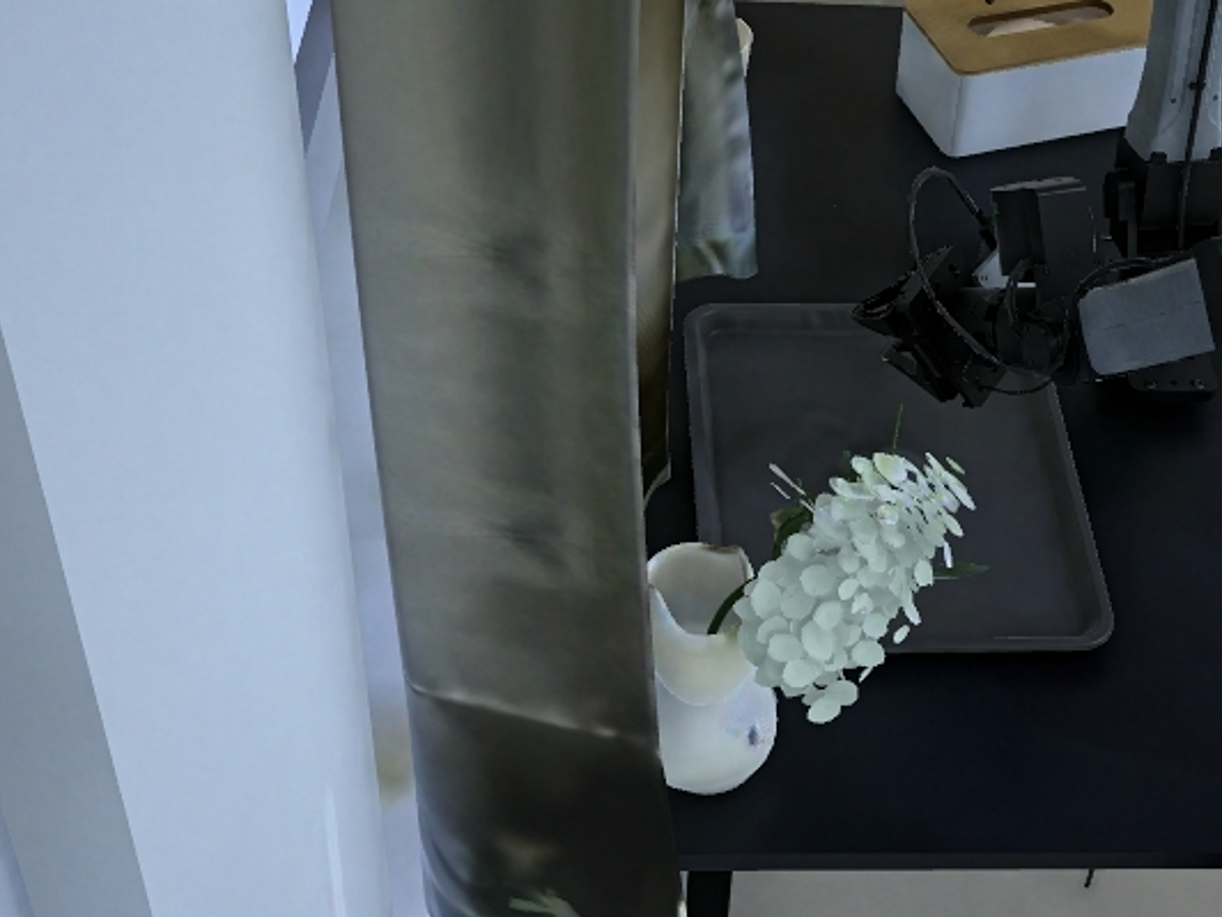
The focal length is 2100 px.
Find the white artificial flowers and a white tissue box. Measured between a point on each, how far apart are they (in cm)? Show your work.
White artificial flowers: pixel (805, 642), depth ≈ 111.9 cm
White tissue box: pixel (1108, 90), depth ≈ 186.7 cm
Gap across the image ≈ 51.3 cm
Depth gap = 186.7 - 111.9 = 74.8 cm
Total distance = √(gap across the image² + depth gap²) = √(51.3² + 74.8²) = 90.7 cm
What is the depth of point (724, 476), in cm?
153.5
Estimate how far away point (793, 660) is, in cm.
111.7
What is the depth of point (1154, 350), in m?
1.26
